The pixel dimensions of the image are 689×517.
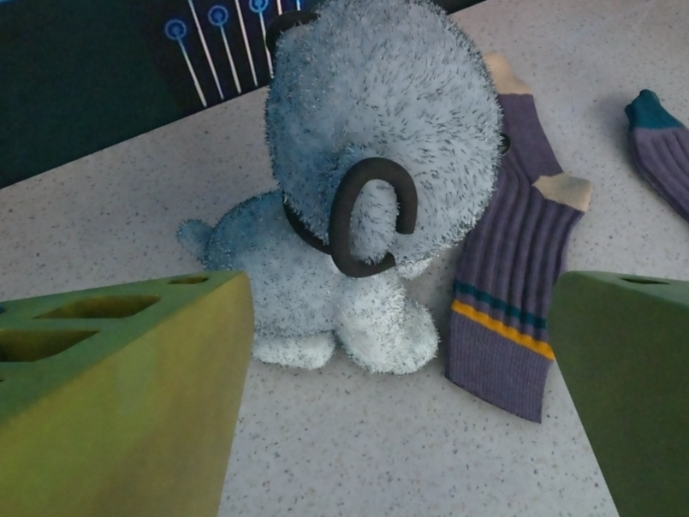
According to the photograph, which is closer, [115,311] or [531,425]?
[115,311]

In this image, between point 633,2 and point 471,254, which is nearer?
point 471,254

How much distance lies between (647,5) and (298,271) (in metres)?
0.556

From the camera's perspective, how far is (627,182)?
35.8cm

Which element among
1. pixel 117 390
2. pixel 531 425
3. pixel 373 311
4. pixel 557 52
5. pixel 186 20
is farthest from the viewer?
pixel 557 52

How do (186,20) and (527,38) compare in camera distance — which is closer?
(186,20)

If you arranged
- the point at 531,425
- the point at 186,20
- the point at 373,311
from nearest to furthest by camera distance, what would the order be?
the point at 373,311, the point at 531,425, the point at 186,20

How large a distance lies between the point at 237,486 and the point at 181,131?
0.989 ft

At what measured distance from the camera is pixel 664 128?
35.1 cm

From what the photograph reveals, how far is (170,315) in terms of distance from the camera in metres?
0.043

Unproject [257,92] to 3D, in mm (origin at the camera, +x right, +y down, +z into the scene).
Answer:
(-89, -170, 395)

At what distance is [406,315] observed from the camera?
0.269m

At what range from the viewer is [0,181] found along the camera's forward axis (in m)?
0.343

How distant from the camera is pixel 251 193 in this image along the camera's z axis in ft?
1.144

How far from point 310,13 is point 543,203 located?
0.871 feet

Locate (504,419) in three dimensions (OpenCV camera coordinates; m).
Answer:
(0.109, 0.109, 0.281)

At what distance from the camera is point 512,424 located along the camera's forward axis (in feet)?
0.918

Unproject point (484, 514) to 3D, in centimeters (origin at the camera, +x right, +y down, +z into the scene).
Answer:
(8.7, 15.8, 26.0)

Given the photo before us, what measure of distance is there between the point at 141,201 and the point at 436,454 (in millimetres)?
305

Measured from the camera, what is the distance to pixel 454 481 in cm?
26.7

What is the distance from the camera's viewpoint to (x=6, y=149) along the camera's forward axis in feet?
1.055

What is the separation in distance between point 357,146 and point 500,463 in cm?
24.5

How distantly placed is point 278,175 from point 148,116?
27.1 centimetres
